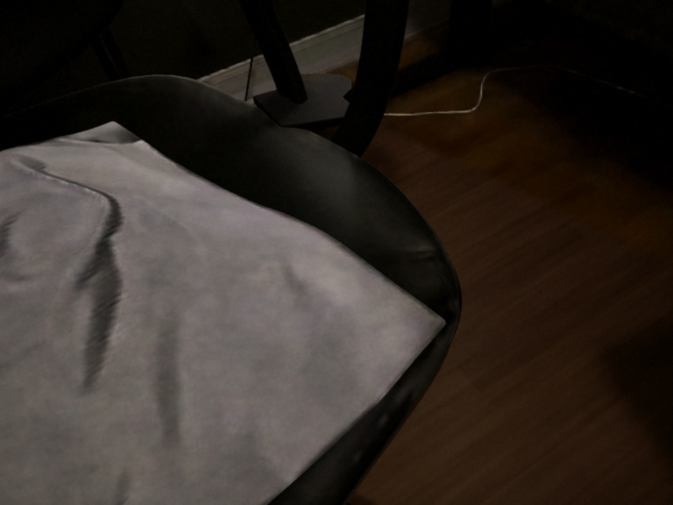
Input: Is the surface at [57, 6] nearer the camera than the surface at [414, 234] is?
A. Yes
B. No
Output: B.
Input: Could you check which is nearer to the camera, the surface at [106, 36] or the surface at [360, 91]?
A. the surface at [360, 91]
B. the surface at [106, 36]
Output: A.
Input: How much distance lies between the surface at [88, 63] and the surface at [57, 6], point to point?
A. 62cm
B. 14cm
C. 29cm
Output: A.
Input: Camera-to-surface at [45, 33] range?
A. 47cm
B. 84cm
Output: A.
